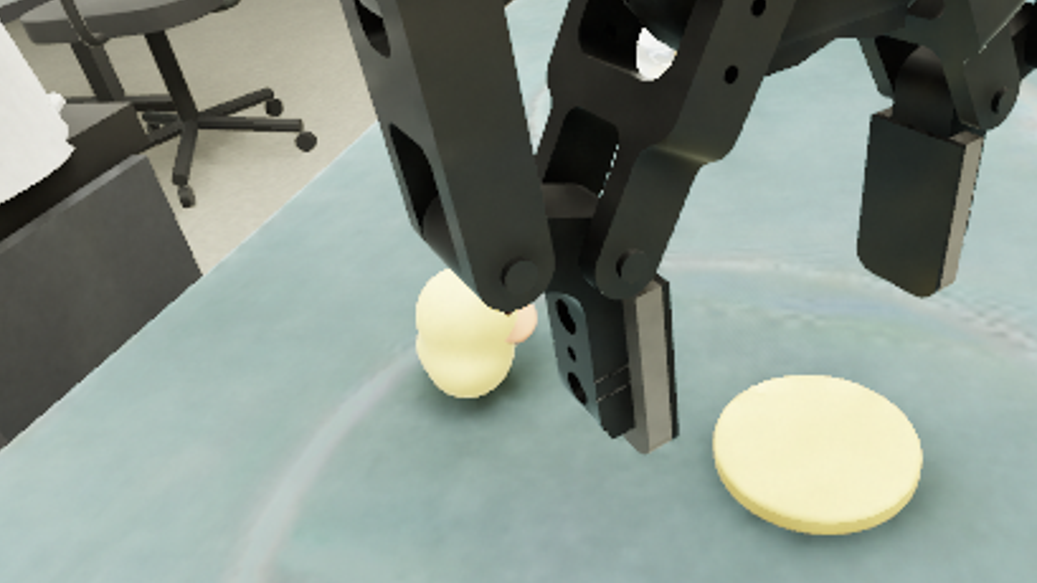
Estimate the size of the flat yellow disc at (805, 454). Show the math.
True span: about 4.7 cm
Edge pixels: (715, 454), (919, 454)
Span in the image = 919 - 715 = 204 px
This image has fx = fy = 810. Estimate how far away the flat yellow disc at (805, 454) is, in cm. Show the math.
Depth = focal length * true span / span in the image = 810 * 4.7 / 204 = 18.7 cm
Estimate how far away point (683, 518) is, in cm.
19.0
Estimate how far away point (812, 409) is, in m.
0.20
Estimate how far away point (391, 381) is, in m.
0.24
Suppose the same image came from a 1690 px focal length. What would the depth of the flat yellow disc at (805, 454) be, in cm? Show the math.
Depth = focal length * true span / span in the image = 1690 * 4.7 / 204 = 38.9 cm
